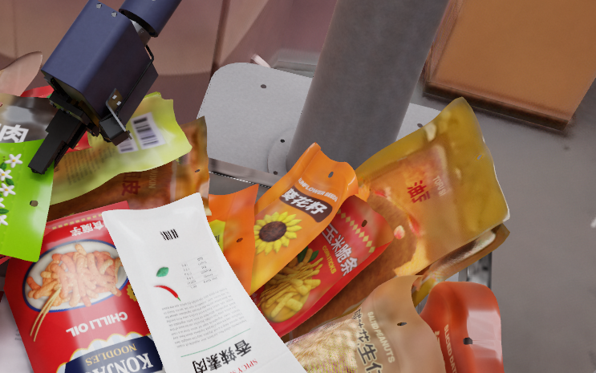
Work out how far point x=153, y=232 is from the camera's viewpoint.
A: 53.1 cm
B: 83.4 cm
C: 130.9 cm

B

Q: distance between the orange sunflower seed packet @ x=297, y=214 and point x=459, y=121?
A: 6.5 cm
B: 11.4 cm
C: 20.2 cm

C

Point x=459, y=121 and point x=404, y=352: which of them is farther from the lens?
A: point x=404, y=352
B: point x=459, y=121

B

Checking: how far is the orange sunflower seed packet @ x=297, y=214 from my camera right now?
A: 90.6 cm
B: 191.6 cm
C: 42.8 cm

A

